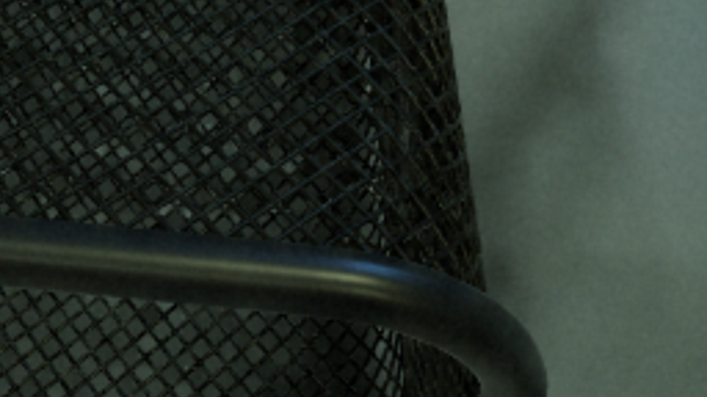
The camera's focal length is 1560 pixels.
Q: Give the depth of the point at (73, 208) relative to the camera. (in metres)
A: Close to 0.236m.
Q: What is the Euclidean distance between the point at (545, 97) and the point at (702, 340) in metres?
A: approx 0.045m
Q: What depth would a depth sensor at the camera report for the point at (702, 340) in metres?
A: Depth: 0.233m.
